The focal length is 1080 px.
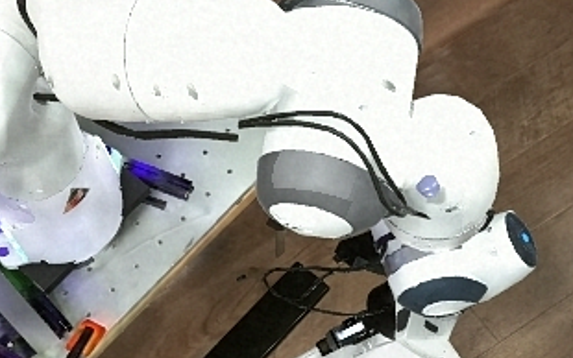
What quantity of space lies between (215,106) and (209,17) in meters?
0.066

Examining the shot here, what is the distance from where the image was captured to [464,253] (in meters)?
1.190

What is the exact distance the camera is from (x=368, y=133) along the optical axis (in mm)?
826

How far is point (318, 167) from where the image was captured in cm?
81.0

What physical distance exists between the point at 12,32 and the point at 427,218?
0.386 m

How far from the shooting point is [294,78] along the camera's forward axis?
32.64 inches

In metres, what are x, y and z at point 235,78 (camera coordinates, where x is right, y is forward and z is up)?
(-0.037, 0.797, 0.073)

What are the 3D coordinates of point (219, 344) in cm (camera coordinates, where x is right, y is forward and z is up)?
(-12.6, 199.1, -30.9)

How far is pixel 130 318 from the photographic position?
1.246m

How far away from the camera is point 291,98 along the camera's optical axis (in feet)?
2.757

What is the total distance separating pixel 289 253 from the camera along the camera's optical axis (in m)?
2.165

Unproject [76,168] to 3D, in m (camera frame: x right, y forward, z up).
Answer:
(-0.216, 1.110, 0.010)

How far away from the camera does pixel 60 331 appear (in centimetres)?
119.4

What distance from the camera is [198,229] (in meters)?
1.266
